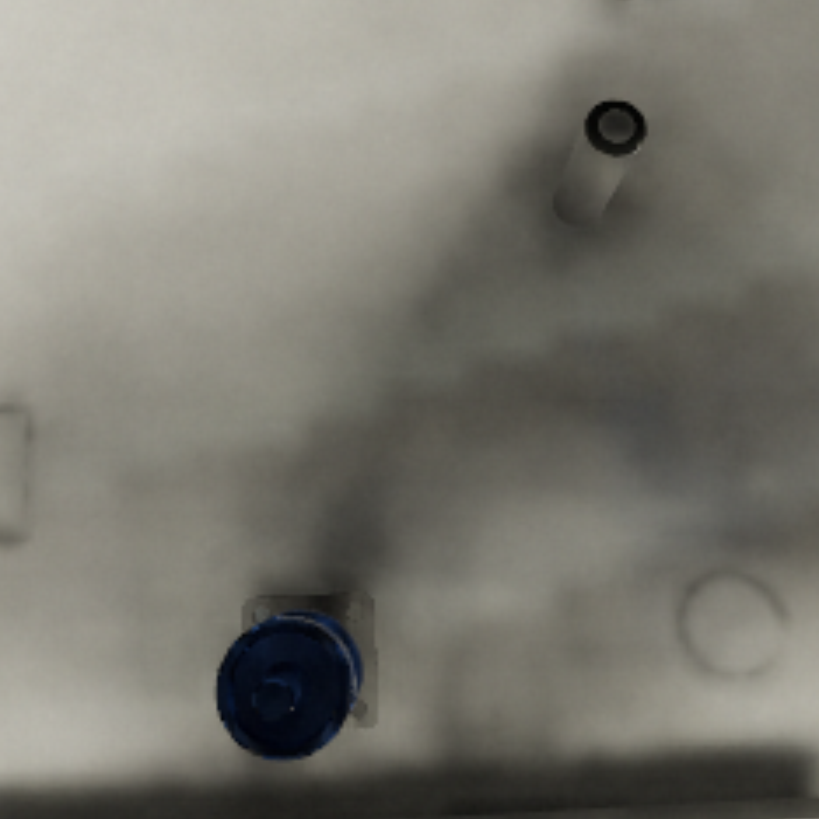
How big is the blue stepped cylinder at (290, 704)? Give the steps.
True size ~ 1.4 cm
Edges: (290, 609), (290, 758)
Size in the image = 758 - 609 = 149 px
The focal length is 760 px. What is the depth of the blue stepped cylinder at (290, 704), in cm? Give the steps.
Distance from the camera = focal length * true size / size in the image = 760 * 1.4 / 149 = 7.1 cm
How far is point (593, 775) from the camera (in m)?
0.10
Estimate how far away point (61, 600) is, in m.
0.10
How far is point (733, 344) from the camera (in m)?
0.11
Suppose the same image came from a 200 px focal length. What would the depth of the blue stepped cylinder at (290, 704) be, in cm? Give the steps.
Distance from the camera = focal length * true size / size in the image = 200 * 1.4 / 149 = 1.9 cm
